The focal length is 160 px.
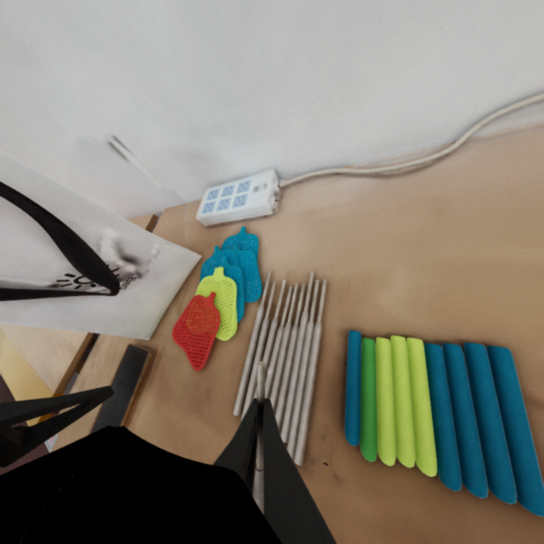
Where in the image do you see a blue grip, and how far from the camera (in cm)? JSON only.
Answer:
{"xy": [491, 418], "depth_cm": 12.3}

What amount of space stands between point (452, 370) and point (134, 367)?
18.08 inches

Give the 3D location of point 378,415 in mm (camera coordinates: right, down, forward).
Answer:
(99, 134, 149)

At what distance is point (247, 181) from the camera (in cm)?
34.9

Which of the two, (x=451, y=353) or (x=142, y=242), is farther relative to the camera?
(x=142, y=242)

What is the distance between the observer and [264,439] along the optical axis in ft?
0.224

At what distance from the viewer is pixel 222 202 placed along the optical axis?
14.12 inches

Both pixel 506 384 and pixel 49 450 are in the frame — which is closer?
pixel 506 384

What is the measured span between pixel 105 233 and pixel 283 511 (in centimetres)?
31.1

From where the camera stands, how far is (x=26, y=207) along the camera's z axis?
0.468 ft

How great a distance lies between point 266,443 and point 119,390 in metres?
0.391

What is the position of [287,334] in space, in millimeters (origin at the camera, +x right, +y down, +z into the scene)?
(20, 83, 213)

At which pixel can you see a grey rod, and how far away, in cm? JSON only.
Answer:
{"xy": [290, 394], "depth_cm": 18.5}

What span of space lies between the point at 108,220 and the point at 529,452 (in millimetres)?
477

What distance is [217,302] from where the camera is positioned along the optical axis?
0.276 meters

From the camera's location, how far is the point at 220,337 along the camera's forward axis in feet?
0.842

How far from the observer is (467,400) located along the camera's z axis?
13.1 centimetres

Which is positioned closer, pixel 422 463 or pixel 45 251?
pixel 422 463

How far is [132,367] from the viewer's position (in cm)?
30.6

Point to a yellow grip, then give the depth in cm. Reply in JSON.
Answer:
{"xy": [418, 397], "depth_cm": 14.2}
